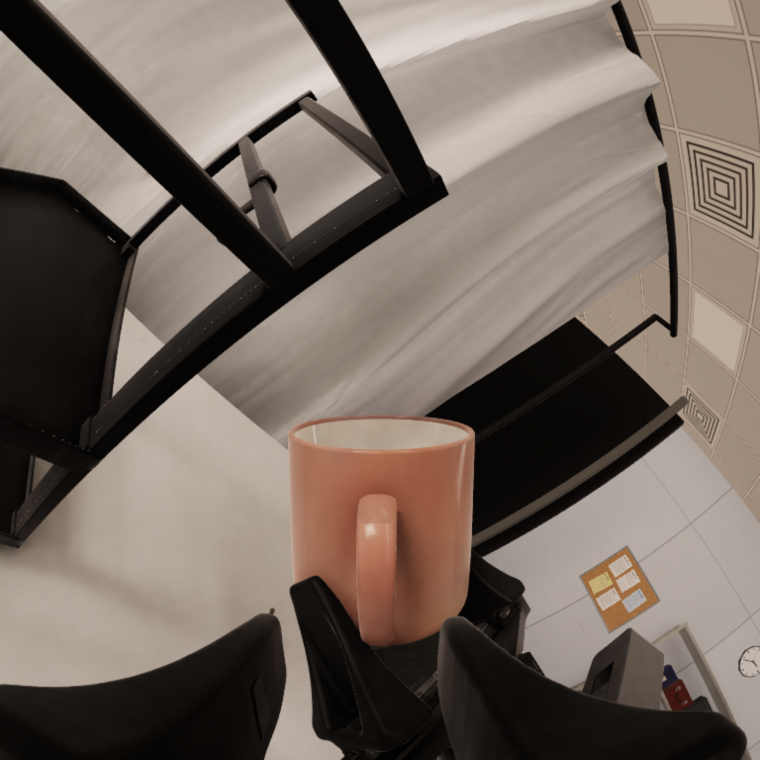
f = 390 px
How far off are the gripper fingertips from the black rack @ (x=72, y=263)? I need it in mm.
approx. 308 millimeters
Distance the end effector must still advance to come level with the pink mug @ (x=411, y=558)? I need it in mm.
approx. 52 millimeters
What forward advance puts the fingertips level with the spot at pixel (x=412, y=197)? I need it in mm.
approx. 38 millimeters
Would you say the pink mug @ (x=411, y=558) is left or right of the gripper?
right
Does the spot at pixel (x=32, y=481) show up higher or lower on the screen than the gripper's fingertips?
higher
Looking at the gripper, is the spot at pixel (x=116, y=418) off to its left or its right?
left
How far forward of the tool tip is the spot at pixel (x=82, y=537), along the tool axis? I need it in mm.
approx. 191 millimeters
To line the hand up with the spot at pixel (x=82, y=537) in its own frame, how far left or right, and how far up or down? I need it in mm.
271 millimeters to the left, 65 millimeters down
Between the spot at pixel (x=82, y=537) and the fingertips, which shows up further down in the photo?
the fingertips
